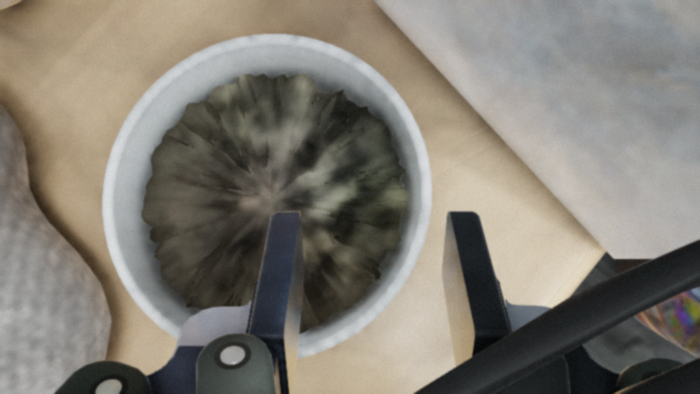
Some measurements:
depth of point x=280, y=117 ~18.4 centimeters
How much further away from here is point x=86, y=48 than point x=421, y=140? ~6.2 centimeters
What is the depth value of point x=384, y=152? ~18.5 centimeters
